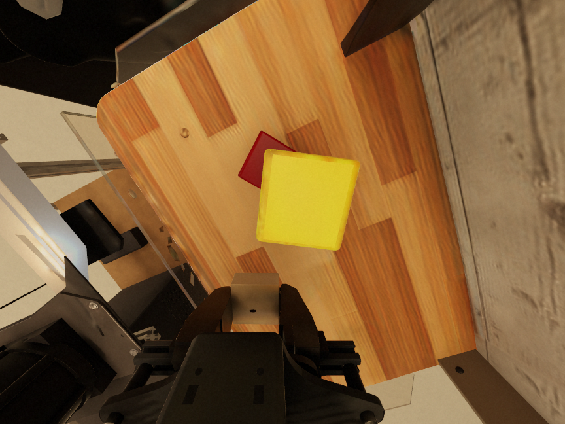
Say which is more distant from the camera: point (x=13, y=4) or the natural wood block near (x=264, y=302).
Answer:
That would be point (x=13, y=4).
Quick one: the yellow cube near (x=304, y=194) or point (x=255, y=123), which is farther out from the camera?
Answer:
Probably point (x=255, y=123).
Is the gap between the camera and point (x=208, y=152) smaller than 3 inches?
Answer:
no
